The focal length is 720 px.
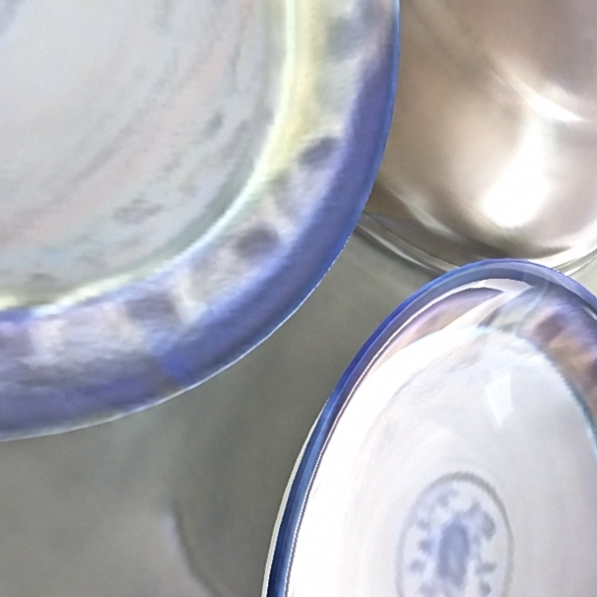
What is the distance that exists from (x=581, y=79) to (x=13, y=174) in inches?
7.44

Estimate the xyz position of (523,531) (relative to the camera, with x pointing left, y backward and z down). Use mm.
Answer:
(-78, -246, 80)

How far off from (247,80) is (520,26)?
101mm

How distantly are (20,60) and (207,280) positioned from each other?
5.8cm

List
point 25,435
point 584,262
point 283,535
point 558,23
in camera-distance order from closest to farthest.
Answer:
point 25,435 → point 283,535 → point 558,23 → point 584,262

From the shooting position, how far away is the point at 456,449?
0.23 metres

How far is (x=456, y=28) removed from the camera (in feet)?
0.68

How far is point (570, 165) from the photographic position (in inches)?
10.08

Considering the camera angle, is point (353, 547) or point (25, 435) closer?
point (25, 435)

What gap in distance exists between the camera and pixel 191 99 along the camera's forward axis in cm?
16.4

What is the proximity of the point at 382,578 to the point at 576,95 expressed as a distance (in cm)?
16.9

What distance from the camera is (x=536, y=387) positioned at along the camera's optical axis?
9.39 inches

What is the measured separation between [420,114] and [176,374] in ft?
0.40

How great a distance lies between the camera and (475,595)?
23.2 centimetres

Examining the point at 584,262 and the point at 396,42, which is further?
the point at 584,262

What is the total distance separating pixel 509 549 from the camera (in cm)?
24.3

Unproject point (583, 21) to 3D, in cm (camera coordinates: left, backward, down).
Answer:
(-9.5, -23.9, -9.3)

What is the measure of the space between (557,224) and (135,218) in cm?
17.0

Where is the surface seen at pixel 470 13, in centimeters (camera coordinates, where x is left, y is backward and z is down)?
(-5.0, -20.7, -8.2)

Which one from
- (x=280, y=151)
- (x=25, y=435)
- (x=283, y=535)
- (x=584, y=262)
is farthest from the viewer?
(x=584, y=262)

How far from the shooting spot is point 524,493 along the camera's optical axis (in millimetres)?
247

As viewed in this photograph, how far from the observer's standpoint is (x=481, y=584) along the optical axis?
235mm
